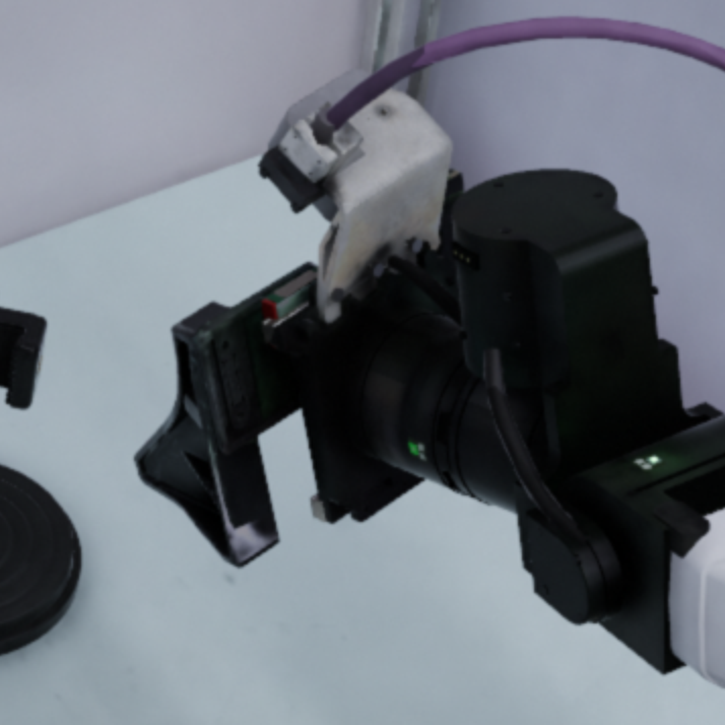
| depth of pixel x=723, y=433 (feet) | 4.3 |
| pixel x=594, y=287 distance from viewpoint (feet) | 4.3 |
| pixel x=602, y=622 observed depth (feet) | 4.3 |
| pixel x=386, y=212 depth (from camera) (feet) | 4.5 |
